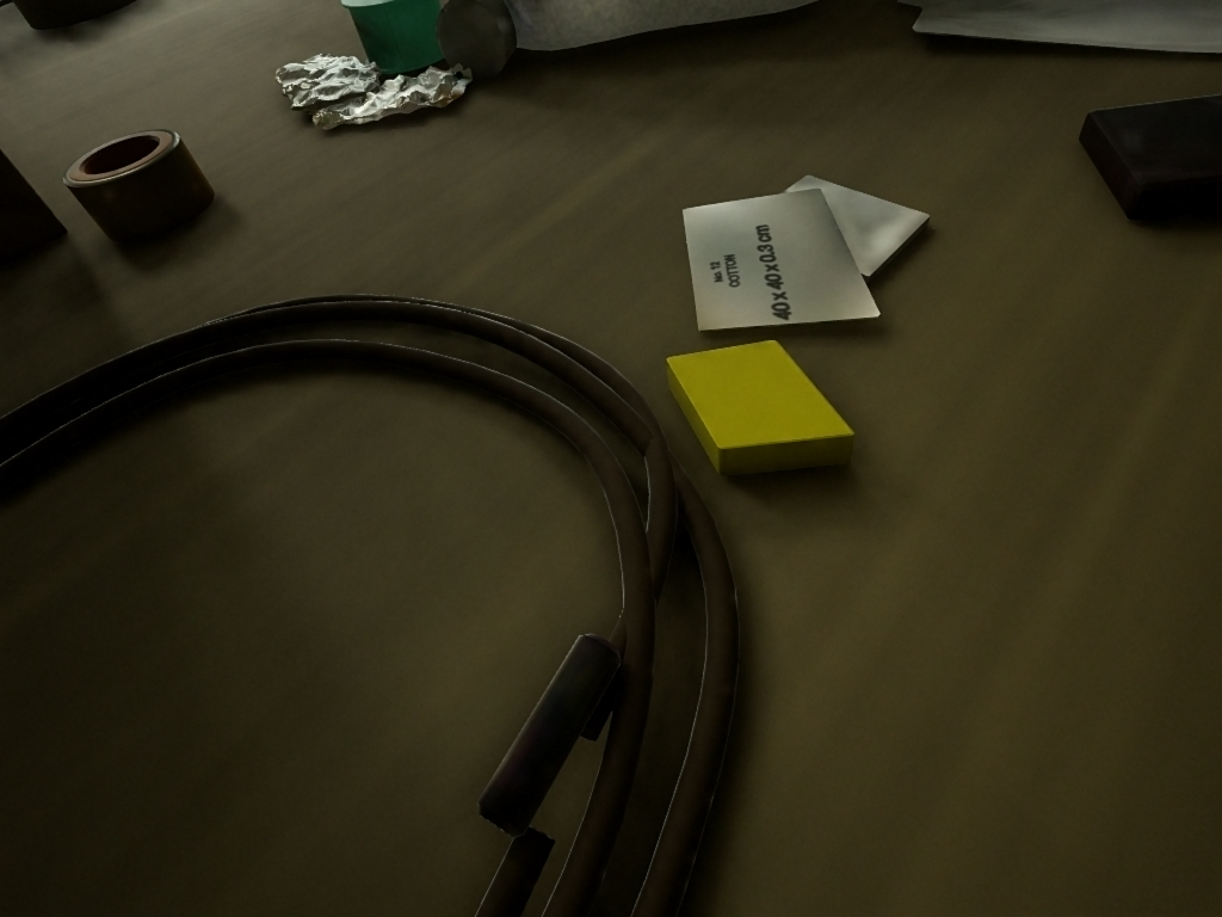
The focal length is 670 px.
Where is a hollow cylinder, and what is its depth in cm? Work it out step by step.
Location: (131, 184)
Edge pixels: (90, 217), (190, 153)
Apparent size = √((190 − 90)² + (217 − 153)²) = 119 px
True size ≈ 4.1 cm
Distance = focal length × true size / apparent size = 670 × 4.1 / 119 = 23.1 cm
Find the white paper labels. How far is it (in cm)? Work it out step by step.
Location: (736, 245)
Edge pixels: (691, 274), (850, 252)
Apparent size = √((850 − 691)² + (274 − 252)²) = 161 px
True size ≈ 4.1 cm
Distance = focal length × true size / apparent size = 670 × 4.1 / 161 = 17.1 cm
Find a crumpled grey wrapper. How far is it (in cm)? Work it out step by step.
Location: (303, 88)
Edge pixels: (281, 91), (378, 66)
Apparent size = √((378 − 281)² + (91 − 66)²) = 100 px
True size ≈ 4.6 cm
Distance = focal length × true size / apparent size = 670 × 4.6 / 100 = 30.8 cm
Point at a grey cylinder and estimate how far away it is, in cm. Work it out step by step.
Location: (488, 25)
Edge pixels: (436, 39), (516, 39)
Apparent size = 516 − 436 = 80 px
True size ≈ 3.5 cm
Distance = focal length × true size / apparent size = 670 × 3.5 / 80 = 29.3 cm
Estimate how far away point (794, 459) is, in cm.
13.2
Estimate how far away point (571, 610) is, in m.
0.122
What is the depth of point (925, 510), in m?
0.125
